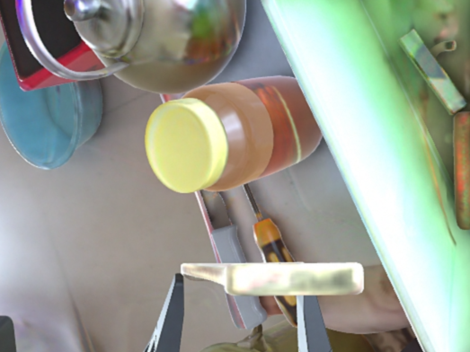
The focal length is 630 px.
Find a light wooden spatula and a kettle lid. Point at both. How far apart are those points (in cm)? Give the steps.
Light wooden spatula: at (329, 276), depth ≈ 11.0 cm
Kettle lid: at (110, 28), depth ≈ 54.2 cm
Gap across the image ≈ 19.8 cm
Depth gap = 54.2 - 11.0 = 43.2 cm
Total distance = √(gap across the image² + depth gap²) = √(19.8² + 43.2²) = 47.5 cm
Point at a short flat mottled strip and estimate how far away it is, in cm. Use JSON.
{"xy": [412, 45], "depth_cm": 47.6}
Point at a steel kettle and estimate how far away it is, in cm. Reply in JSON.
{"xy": [212, 8], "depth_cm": 54.4}
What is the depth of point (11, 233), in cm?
188.6
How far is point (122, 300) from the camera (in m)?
1.61
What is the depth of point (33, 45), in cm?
50.2
